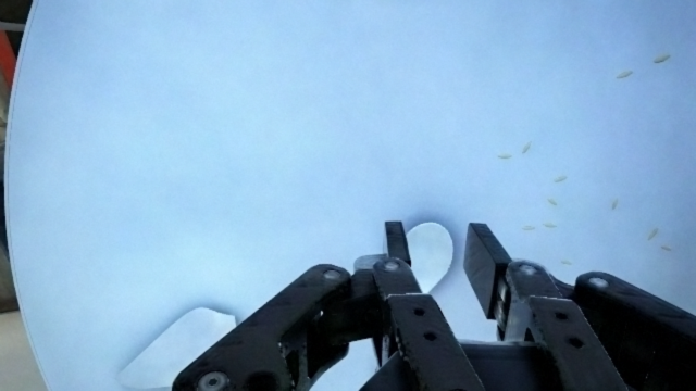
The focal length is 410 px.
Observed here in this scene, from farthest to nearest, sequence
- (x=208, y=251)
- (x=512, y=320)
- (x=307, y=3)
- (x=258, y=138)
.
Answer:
(x=208, y=251) > (x=258, y=138) > (x=307, y=3) > (x=512, y=320)

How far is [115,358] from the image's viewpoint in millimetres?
282

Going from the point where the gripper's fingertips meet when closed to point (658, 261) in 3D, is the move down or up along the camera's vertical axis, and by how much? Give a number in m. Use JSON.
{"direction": "down", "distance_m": 0.020}

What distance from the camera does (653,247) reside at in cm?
24.3

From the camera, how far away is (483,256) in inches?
5.80

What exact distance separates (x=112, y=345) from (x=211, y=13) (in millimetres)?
227

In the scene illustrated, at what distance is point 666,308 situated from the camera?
106mm

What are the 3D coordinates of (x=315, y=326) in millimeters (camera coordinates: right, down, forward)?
(-10, 42, 131)

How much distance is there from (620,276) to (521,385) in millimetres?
212

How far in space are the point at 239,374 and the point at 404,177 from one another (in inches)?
6.67

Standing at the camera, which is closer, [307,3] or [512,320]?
[512,320]

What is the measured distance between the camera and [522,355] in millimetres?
92

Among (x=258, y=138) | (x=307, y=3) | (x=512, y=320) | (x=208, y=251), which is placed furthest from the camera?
(x=208, y=251)

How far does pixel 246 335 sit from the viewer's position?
9.4 centimetres

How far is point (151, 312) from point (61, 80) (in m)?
0.150

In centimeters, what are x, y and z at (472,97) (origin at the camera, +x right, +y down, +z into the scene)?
(6.8, -5.3, 22.1)

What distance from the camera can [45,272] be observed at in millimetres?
263

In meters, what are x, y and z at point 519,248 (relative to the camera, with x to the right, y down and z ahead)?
(0.103, 0.032, 0.246)

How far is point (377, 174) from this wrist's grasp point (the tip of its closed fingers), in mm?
74

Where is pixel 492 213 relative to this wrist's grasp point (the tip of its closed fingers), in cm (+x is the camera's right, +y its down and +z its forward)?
(5.0, -0.9, 6.9)

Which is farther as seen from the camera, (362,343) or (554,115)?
(362,343)

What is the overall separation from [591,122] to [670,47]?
0.051 meters

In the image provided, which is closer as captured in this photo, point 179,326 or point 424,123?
point 424,123

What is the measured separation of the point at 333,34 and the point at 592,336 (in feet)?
0.595

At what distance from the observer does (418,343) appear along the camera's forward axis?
0.279 feet

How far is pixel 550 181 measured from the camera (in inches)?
9.20

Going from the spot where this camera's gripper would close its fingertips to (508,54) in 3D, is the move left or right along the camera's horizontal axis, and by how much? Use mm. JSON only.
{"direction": "right", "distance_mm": 49}
